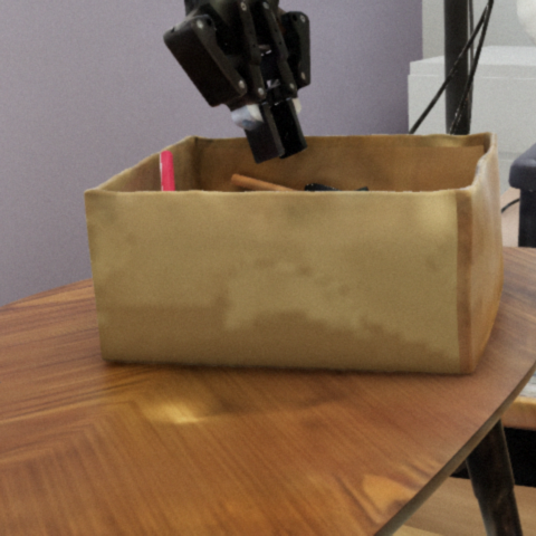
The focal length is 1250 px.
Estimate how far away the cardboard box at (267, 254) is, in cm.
74.0
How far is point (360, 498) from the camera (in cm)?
56.9
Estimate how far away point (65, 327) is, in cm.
83.7
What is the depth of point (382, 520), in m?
0.55
